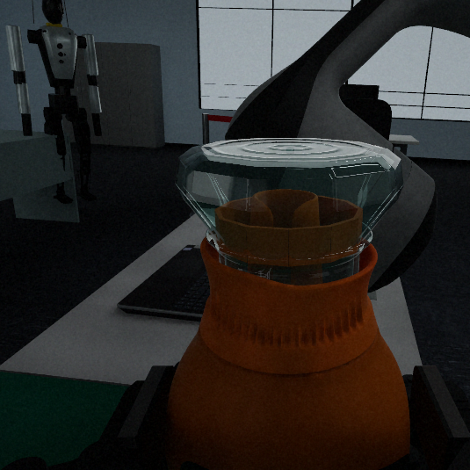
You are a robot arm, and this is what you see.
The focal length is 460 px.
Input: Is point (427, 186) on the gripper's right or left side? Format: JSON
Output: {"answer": "right"}
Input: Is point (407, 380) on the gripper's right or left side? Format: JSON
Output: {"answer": "right"}
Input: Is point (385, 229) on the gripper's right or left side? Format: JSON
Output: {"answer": "right"}
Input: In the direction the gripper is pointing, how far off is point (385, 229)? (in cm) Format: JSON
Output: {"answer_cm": 18.1}
